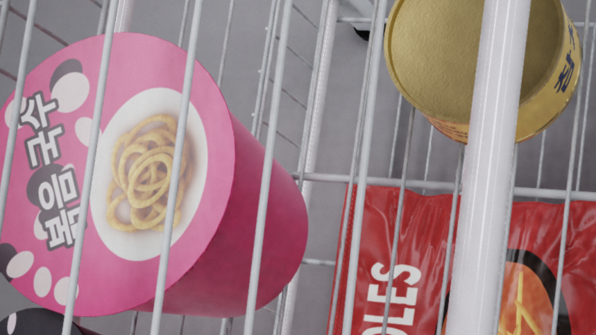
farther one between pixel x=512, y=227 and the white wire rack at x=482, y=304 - pixel x=512, y=227
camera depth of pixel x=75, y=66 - 52.9 centimeters
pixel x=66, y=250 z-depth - 51.1 centimeters
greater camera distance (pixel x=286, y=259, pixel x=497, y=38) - pixel x=286, y=259
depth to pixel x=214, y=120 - 50.1 centimeters
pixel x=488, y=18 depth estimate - 30.4 centimeters
